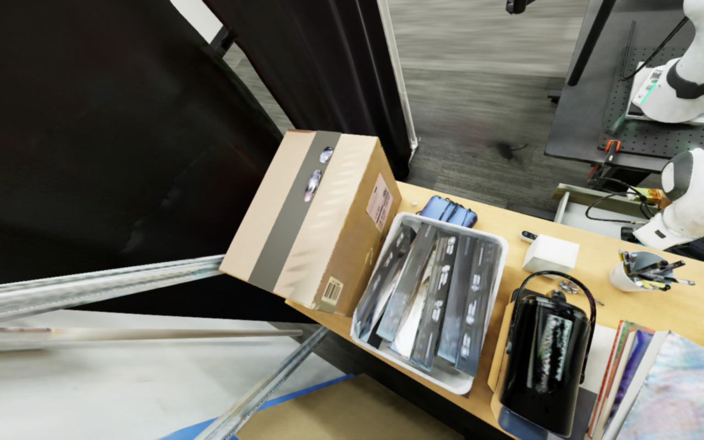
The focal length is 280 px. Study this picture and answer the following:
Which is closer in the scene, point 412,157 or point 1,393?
point 1,393

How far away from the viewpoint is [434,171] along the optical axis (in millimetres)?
1949

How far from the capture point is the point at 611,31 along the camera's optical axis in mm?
1093

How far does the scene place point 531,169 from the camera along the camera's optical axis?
5.699 ft

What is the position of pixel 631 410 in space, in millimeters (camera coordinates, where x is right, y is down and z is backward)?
(388, 264, -387)

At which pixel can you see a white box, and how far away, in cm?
[550,253], 58.6 cm

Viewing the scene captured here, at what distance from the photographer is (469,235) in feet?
2.132

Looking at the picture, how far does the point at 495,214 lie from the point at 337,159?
0.471m

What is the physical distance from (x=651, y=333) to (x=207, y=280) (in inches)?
45.60

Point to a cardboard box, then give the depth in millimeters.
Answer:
(290, 240), 589 millimeters

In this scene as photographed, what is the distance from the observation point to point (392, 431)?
3.392ft

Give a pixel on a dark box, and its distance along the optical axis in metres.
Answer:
(468,355), 0.516 metres

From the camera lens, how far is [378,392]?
1387mm

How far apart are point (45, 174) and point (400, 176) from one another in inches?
67.15

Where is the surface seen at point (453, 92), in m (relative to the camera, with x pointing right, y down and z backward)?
(0.784, -0.988, -2.150)

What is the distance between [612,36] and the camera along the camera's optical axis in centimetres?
108.4

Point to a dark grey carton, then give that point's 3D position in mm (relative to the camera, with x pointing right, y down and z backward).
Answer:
[437,271], at (189, 115, -614)

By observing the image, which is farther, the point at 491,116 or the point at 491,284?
the point at 491,116

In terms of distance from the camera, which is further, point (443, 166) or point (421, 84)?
point (421, 84)

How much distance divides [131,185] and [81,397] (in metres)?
0.478

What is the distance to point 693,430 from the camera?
36.1 cm
